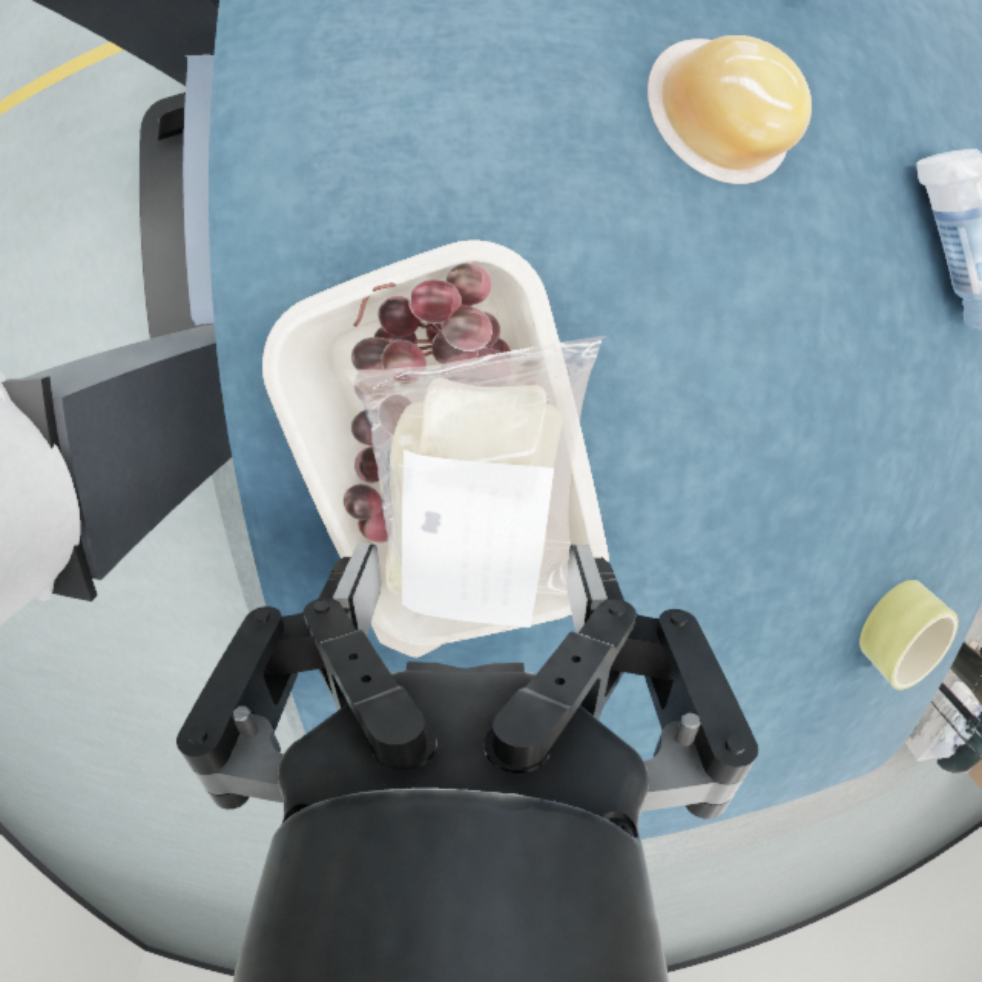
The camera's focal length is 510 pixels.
Which of the jelly cup at pixel (752, 112) or the packaged food at pixel (459, 427) is nearest the gripper's fingertips?
A) the jelly cup B) the packaged food

B) the packaged food

What offset, measured in the gripper's frame, separates the fingertips from the dark red grapes at pixel (441, 299)?
A) left by 0.4 in, up by 3.8 in and forward by 0.9 in B) left by 0.4 in, down by 3.8 in and forward by 0.9 in

A) left by 0.4 in, up by 3.8 in and forward by 0.9 in

sideways offset pixel (568, 201) vs gripper
A) left by 1.8 in B) right by 1.8 in

B) right by 1.8 in

